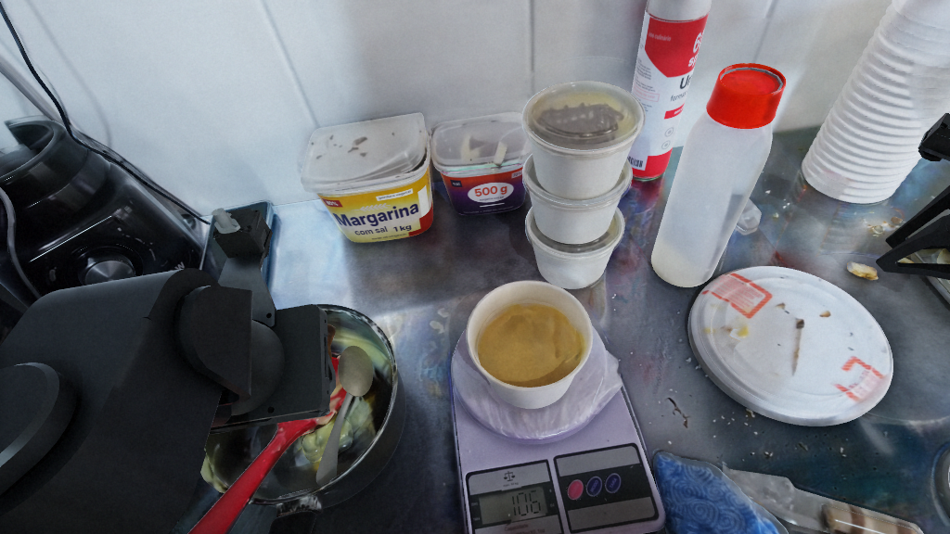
Question: Is the width of the white cup at [515, 343] above 70 millimeters?
Answer: Yes

Question: Which lies at the greater depth: the margarine tub at [389, 201] or the translucent plastic bottle at [700, 200]?
Answer: The margarine tub

Question: Which sits closer to the camera, the white cup at [515, 343] or the margarine tub lid at [340, 146], in this frame?
Answer: The white cup

Question: What's the spatial distance between the translucent plastic bottle at [700, 200] and the white cup at [515, 343]? I need it in millimetres.
Answer: 209 millimeters

